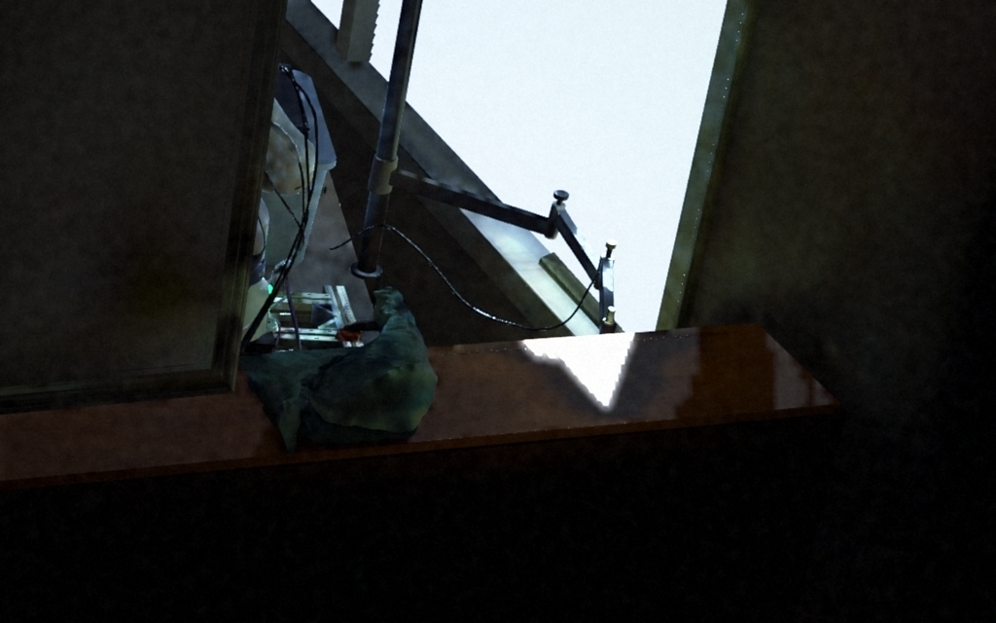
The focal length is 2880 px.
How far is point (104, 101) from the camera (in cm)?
330.4
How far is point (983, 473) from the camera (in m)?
4.123
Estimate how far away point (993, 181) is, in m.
3.883
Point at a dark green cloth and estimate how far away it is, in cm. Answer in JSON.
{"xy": [295, 393], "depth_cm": 375.9}
